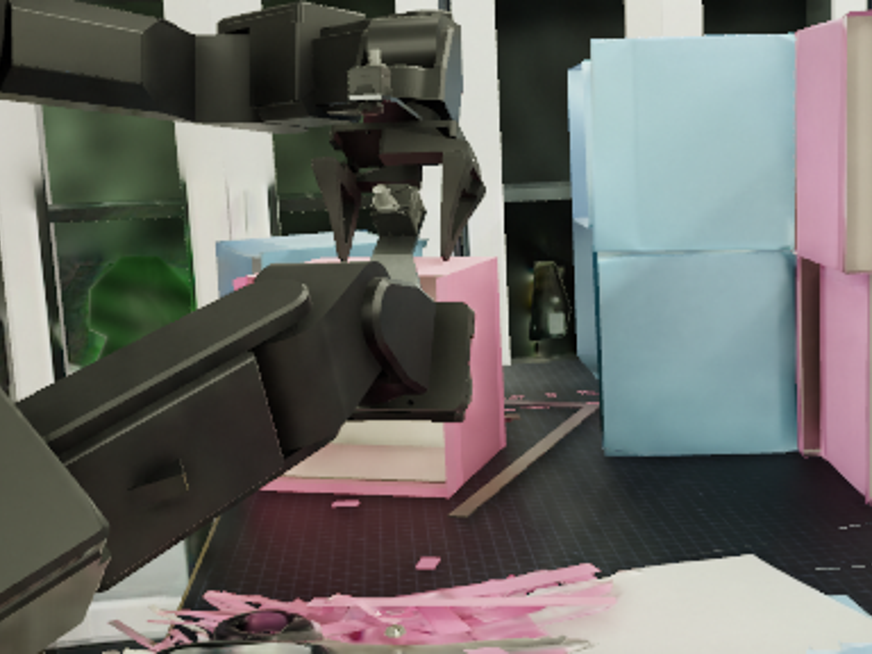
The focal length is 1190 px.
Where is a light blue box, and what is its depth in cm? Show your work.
Location: (657, 169)
Endpoints: (692, 36), (695, 249)
Size in the image = √((695 − 692)² + (249 − 36)²) = 213 px
Real size ≈ 15.6 cm
Depth = focal length × real size ÷ size in the image = 1190 × 15.6 ÷ 213 = 87.2 cm
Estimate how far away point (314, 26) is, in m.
1.098
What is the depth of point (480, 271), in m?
0.900
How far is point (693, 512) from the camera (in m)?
0.785
